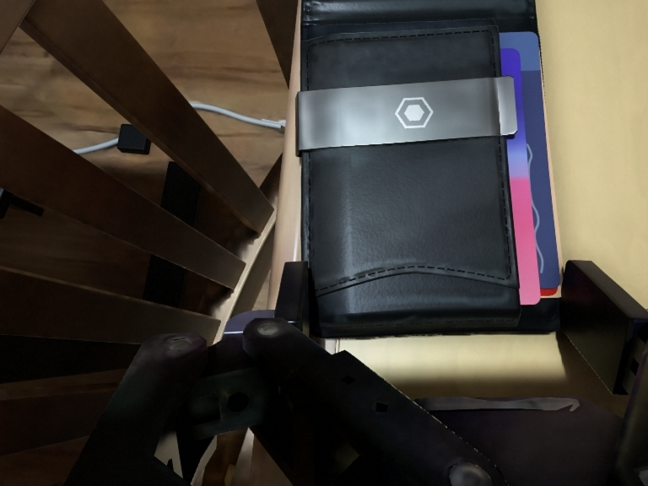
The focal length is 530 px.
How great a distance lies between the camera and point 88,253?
97.0 cm

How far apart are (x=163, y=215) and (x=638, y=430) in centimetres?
21.4

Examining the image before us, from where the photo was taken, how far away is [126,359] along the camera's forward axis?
0.703 meters

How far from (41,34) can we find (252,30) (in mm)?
962

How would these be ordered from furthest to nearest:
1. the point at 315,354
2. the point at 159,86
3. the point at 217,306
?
the point at 217,306, the point at 159,86, the point at 315,354

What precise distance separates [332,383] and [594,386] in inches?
4.46

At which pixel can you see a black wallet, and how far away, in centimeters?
(393, 119), 17.0 centimeters

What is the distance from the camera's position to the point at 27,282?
7.19 inches

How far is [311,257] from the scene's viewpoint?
166mm

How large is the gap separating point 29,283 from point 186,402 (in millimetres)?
103

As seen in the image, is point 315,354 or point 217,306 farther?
point 217,306

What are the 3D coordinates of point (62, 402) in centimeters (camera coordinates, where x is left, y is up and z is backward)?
(10.8, -6.6, -22.1)

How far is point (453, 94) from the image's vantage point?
0.559 feet

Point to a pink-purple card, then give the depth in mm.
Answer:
[524, 195], 166 mm

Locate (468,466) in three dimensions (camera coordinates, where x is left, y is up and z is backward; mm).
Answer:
(-20, -31, -74)

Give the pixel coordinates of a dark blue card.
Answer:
[531, 76]

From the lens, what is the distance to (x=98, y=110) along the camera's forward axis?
1021mm

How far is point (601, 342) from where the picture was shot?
138 mm

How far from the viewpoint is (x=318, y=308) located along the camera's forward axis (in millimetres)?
164

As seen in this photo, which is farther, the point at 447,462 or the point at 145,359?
the point at 145,359
